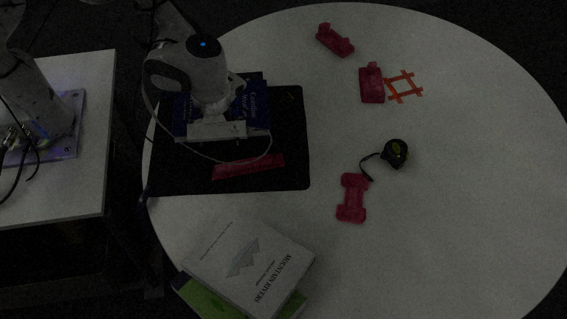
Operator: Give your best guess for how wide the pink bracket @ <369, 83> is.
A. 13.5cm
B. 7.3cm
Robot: B. 7.3cm
